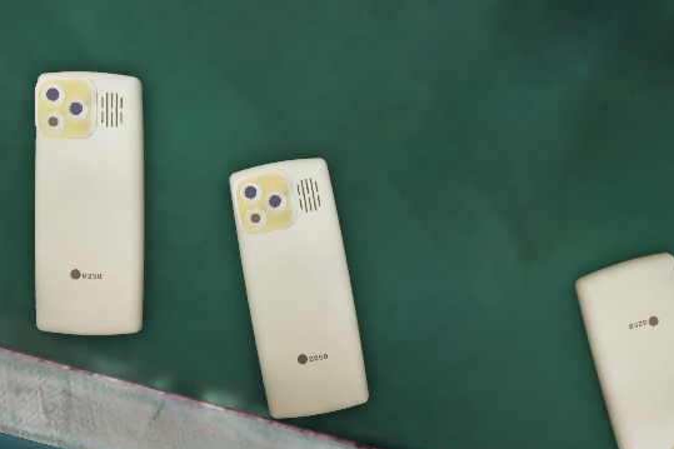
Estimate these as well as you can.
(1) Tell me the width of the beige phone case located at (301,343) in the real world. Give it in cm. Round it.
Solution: approximately 5cm
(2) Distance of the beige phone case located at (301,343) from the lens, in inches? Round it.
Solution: approximately 12in
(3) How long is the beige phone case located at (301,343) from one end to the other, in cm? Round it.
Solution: approximately 13cm
